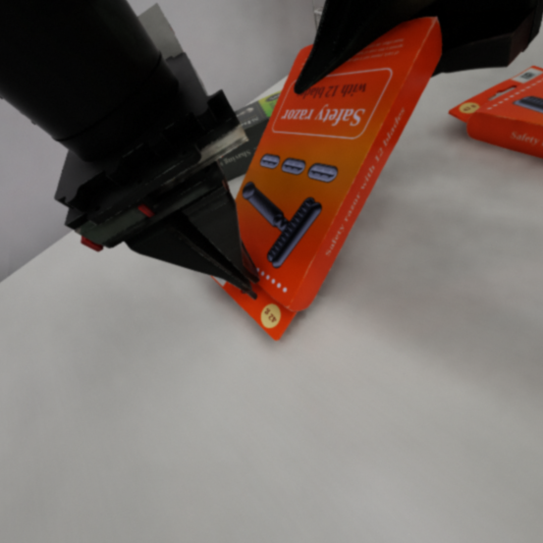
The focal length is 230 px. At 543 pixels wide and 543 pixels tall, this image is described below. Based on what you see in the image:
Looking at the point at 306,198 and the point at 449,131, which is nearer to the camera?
the point at 306,198

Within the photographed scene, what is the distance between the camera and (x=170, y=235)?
106 mm

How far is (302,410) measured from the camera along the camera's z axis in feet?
0.44

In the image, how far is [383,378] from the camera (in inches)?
5.06

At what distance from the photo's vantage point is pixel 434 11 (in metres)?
0.14

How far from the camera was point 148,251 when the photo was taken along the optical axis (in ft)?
0.36

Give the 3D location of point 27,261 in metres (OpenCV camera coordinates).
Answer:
(-0.448, -0.018, 0.445)

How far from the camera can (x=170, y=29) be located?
0.13 metres

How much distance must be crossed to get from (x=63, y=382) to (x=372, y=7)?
361 mm

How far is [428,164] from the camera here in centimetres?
22.1

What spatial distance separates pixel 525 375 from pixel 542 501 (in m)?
0.05

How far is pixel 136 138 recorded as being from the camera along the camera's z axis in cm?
9.2

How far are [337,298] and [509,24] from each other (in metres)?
0.17

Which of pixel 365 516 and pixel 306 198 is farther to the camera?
pixel 306 198

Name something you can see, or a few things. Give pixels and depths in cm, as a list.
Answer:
- orange shaving razor box (299, 172): 15.5 cm

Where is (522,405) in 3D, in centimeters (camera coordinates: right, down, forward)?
(11.7, 6.2, 10.3)

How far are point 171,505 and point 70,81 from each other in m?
0.19

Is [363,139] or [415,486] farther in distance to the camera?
[363,139]
